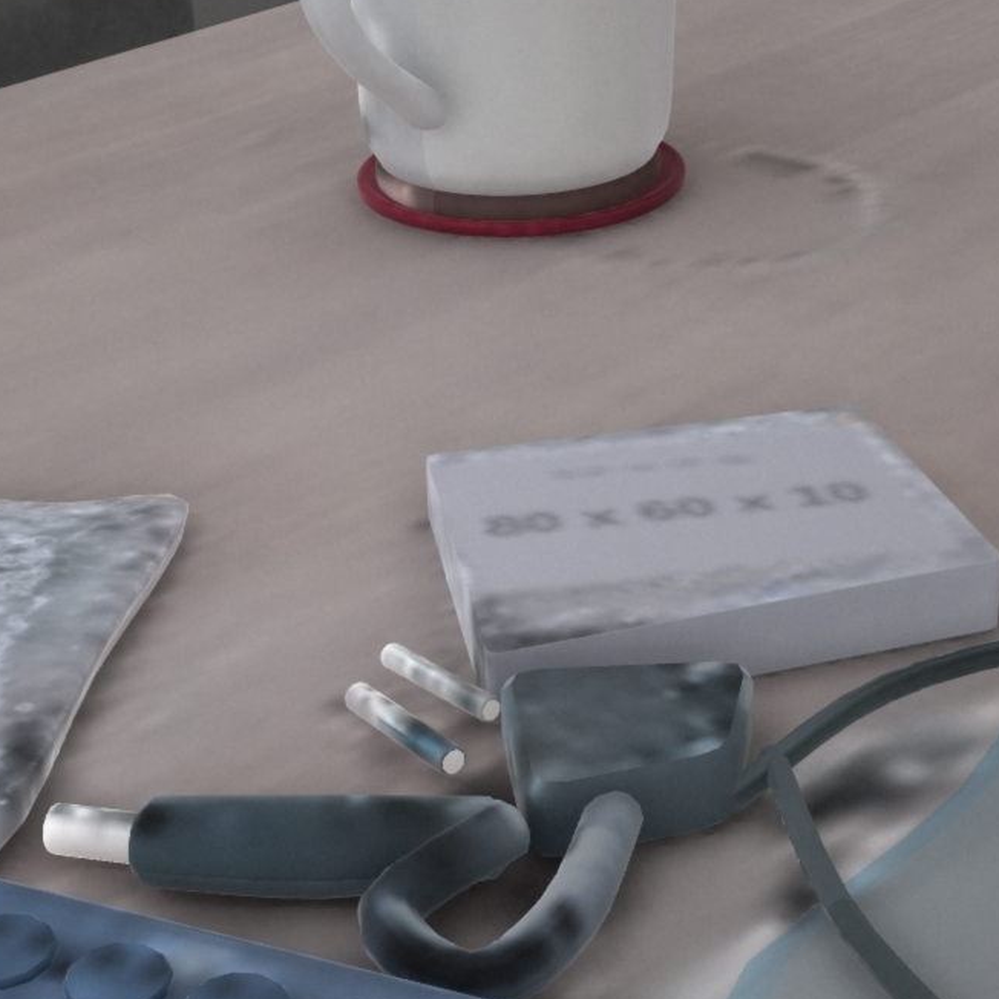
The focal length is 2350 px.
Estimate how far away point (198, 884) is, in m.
0.344
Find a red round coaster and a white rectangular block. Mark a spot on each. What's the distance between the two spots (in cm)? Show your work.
Red round coaster: pixel (547, 227), depth ≈ 59.4 cm
White rectangular block: pixel (889, 567), depth ≈ 40.0 cm
Difference across the image ≈ 8.5 cm
Depth difference = 59.4 - 40.0 = 19.4 cm
Distance = √(difference across the image² + depth difference²) = √(8.5² + 19.4²) = 21.2 cm
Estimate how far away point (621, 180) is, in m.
0.601
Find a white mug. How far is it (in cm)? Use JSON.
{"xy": [555, 91], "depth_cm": 57.8}
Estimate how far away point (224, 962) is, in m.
0.313
